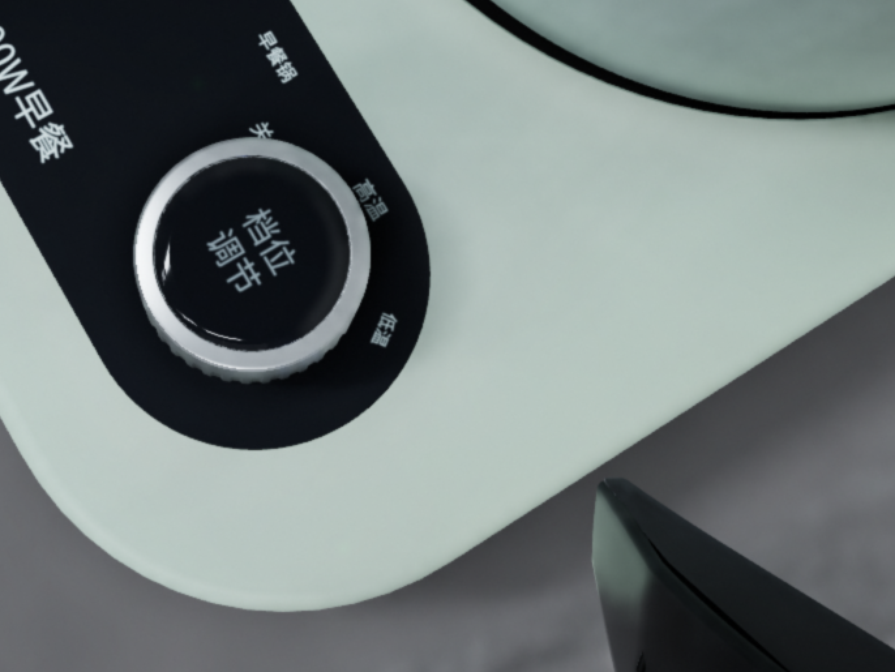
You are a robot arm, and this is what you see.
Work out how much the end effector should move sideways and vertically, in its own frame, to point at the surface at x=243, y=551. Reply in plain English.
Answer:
To center the surface at x=243, y=551 on the tool axis, the gripper moves 0.4 cm left and 4.1 cm down.
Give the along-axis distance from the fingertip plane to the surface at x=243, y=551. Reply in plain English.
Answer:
Projected onto the approach axis, the distance from the fingertips to the surface at x=243, y=551 comes to 6.1 cm.
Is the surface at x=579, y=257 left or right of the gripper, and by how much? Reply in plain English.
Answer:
Seen from the wrist camera, the surface at x=579, y=257 is offset from the fingertips by 4.7 cm right.
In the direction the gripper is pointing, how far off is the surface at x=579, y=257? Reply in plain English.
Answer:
Depth-wise, along the approach, the surface at x=579, y=257 lies in front of the fingers by 8.2 cm.
